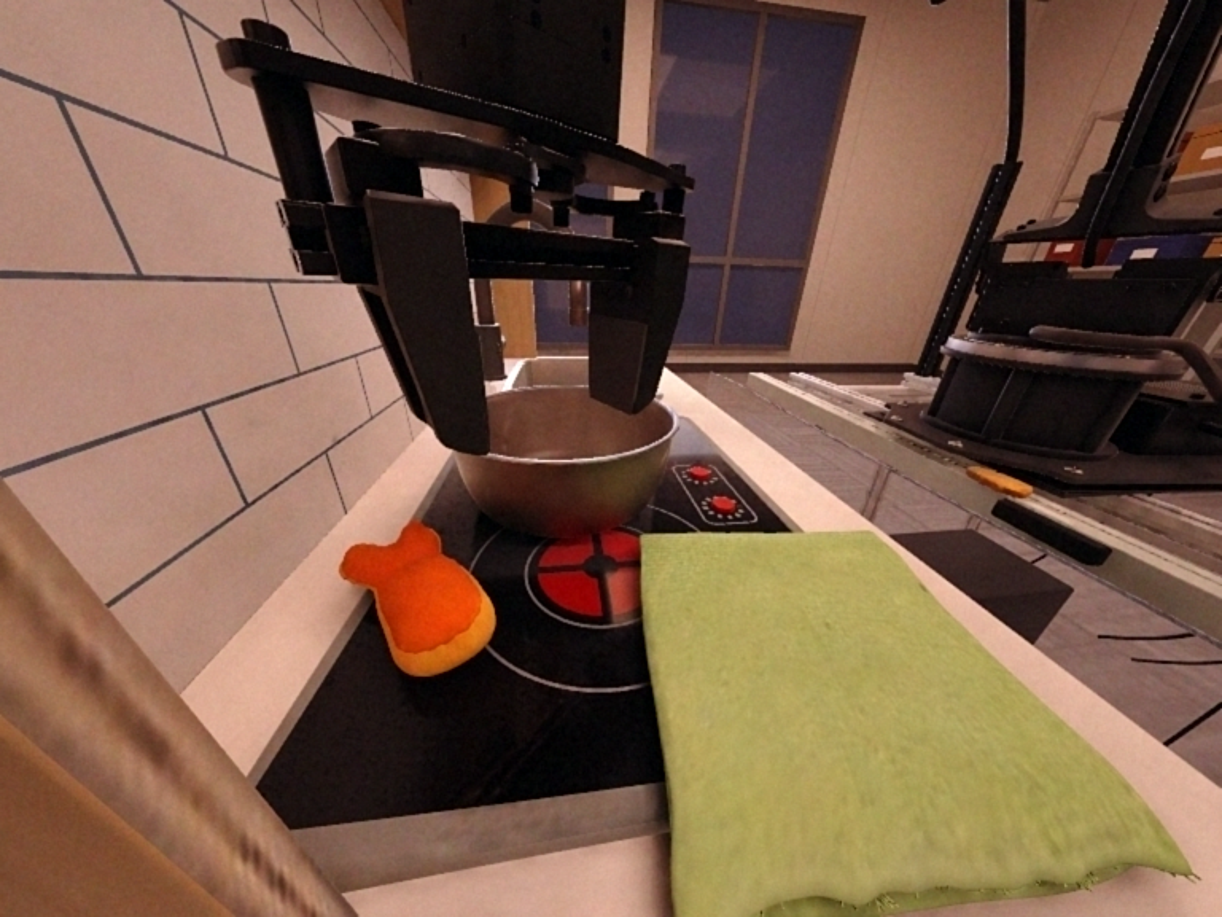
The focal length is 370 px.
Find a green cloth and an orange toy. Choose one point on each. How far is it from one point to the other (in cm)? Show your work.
Green cloth: at (855, 715), depth ≈ 9.3 cm
Orange toy: at (417, 596), depth ≈ 11.0 cm
Offset in the image plane ≈ 12.3 cm
Depth offset = 11.0 − 9.3 = 1.7 cm
Total distance = √(offset in the image plane² + depth offset²) = √(12.3² + 1.7²) = 12.4 cm
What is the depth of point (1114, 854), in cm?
7.4
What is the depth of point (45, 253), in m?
0.082
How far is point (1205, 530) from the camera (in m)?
0.196
